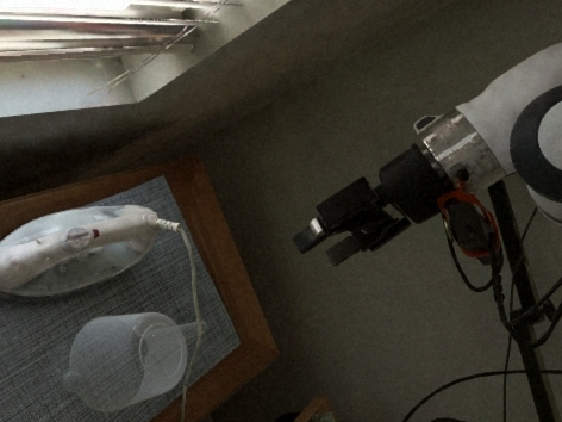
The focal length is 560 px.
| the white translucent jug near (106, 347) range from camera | 72.1 cm |
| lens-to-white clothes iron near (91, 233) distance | 69.3 cm |
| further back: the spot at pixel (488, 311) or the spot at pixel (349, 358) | the spot at pixel (349, 358) |
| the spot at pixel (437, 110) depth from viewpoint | 109.2 cm |
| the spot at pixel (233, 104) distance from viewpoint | 114.4 cm |
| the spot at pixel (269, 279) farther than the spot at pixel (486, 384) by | 24.3 cm |
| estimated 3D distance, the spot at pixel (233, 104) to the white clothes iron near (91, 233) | 53.3 cm |
